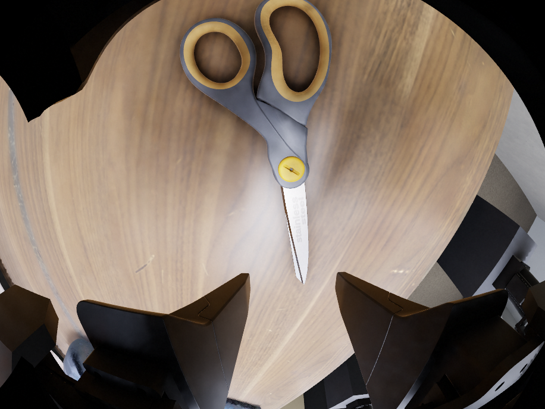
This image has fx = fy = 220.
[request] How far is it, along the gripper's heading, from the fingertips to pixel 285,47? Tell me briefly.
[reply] 24 mm or so.
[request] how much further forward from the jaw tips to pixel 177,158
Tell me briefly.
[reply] Approx. 40 mm.
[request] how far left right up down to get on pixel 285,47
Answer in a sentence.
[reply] The move is 4 mm left and 131 mm up.
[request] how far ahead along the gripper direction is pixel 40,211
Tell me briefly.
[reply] Still 45 mm.
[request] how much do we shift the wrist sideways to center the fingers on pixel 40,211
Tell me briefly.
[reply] From here, 271 mm left.
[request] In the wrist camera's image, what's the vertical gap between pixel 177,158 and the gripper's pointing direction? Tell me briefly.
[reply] Estimate: 65 mm up.
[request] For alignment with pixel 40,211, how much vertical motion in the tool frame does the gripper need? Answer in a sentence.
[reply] Pixel 40,211 is 36 mm up.
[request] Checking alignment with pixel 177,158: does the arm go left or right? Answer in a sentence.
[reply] Pretty sure it's left.
